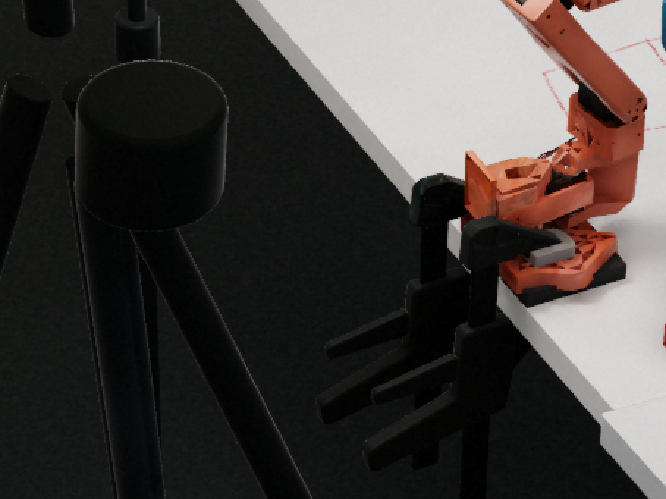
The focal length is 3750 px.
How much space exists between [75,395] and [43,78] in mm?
553

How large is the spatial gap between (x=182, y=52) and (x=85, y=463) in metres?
0.708

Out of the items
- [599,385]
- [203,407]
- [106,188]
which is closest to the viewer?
[106,188]

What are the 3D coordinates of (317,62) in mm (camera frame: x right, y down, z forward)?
(-12, -142, 2838)

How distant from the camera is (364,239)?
153.82 inches

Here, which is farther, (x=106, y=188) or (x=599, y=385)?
(x=599, y=385)

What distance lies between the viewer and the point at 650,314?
102.16 inches

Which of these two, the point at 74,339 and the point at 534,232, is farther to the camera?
the point at 74,339

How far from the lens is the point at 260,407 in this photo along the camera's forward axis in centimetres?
213.1

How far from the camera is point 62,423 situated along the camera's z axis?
12.030ft

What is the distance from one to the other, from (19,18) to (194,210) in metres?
2.289

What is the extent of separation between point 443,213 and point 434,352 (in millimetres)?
123

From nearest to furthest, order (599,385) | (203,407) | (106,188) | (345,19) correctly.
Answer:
(106,188) < (599,385) < (345,19) < (203,407)

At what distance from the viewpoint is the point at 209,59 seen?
417.0 centimetres

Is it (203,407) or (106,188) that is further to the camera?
(203,407)

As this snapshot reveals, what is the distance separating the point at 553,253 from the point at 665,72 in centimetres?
28.8

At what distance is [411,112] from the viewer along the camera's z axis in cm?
278.7

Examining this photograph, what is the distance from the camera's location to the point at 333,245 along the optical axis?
3898 mm

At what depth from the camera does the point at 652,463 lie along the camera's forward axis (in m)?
2.469

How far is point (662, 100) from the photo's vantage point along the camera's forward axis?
280.2 centimetres

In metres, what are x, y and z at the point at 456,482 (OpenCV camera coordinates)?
(0.119, 0.223, 3.601)

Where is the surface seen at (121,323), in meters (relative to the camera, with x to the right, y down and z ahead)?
(-0.121, 0.042, 2.147)

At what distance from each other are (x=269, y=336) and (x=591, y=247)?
1188 mm
